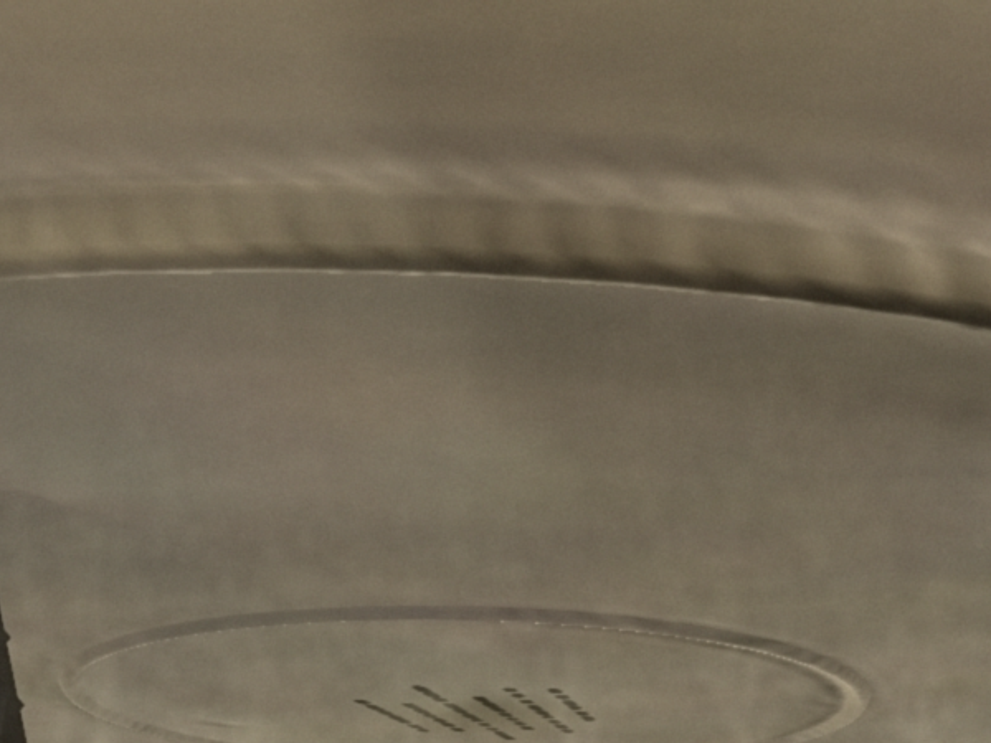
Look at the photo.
<question>How far across, left or right, is the surface at (388, 586) from the jaws (inches)?</question>
<answer>Estimate: 0.5 in left.</answer>
<question>Determine how far the end effector tips are from the surface at (542, 610). Use inches.</question>
<answer>My estimate: 1.1 in.</answer>
<question>How far ahead of your fingertips is the surface at (388, 586), counting only the way the gripper faces (inches)?</question>
<answer>Roughly 0.8 in ahead of the tips.</answer>
